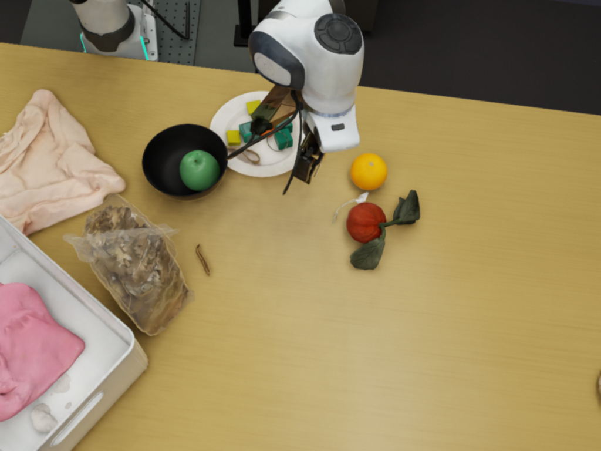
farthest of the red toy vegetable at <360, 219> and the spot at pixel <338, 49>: The red toy vegetable at <360, 219>.
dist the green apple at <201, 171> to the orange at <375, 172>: 0.348 m.
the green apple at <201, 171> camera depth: 1.083 m.
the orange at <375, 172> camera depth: 1.118 m.
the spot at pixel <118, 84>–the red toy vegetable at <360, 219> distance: 0.648 m.
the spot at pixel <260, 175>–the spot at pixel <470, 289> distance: 0.478 m.
